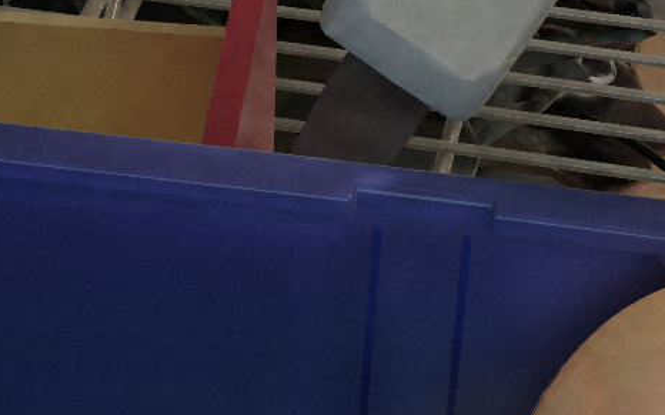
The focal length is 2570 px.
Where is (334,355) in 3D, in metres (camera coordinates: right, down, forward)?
(0.000, 0.027, 0.469)

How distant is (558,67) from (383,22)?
79.8 cm

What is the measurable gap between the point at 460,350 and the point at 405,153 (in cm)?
73.6

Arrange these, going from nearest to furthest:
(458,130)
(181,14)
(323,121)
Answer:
1. (323,121)
2. (458,130)
3. (181,14)

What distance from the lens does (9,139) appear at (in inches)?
18.01

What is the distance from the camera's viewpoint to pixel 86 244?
18.30 inches

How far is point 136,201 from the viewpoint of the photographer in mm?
458

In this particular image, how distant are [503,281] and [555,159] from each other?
25.0 cm

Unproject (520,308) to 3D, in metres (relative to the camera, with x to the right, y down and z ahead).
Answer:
(0.034, 0.018, 0.460)

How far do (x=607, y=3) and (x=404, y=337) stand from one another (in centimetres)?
53.3

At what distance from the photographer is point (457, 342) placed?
0.464m

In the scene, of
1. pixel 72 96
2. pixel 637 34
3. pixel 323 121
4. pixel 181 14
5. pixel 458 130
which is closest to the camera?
pixel 323 121

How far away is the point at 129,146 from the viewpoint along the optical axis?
45.7 centimetres

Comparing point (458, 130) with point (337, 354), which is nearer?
point (337, 354)

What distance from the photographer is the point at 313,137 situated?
541 mm

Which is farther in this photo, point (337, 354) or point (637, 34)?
point (637, 34)

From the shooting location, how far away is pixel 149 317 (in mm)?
471

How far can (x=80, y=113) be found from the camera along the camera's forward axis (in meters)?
0.628

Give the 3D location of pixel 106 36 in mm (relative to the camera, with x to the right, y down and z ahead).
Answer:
(-54, -41, 615)

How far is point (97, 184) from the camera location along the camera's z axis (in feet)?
1.488

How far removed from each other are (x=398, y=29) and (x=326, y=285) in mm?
50

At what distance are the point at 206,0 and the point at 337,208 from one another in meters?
0.324

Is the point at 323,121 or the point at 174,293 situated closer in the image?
the point at 174,293
